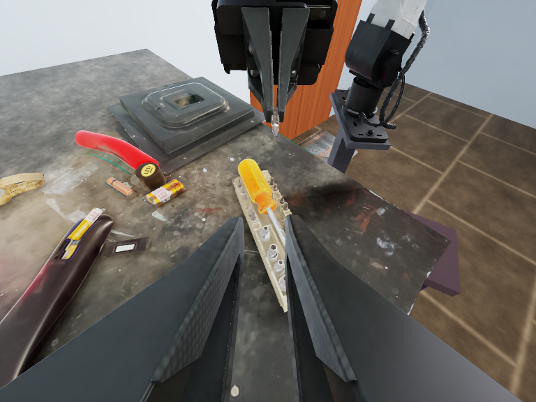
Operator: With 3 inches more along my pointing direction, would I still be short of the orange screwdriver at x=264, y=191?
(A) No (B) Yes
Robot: (B)
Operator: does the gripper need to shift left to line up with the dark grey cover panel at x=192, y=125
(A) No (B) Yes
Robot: (B)
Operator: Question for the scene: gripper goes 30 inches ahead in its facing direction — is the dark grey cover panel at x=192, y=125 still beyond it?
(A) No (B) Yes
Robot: (A)
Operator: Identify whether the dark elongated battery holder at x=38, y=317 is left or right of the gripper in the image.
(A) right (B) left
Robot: (B)
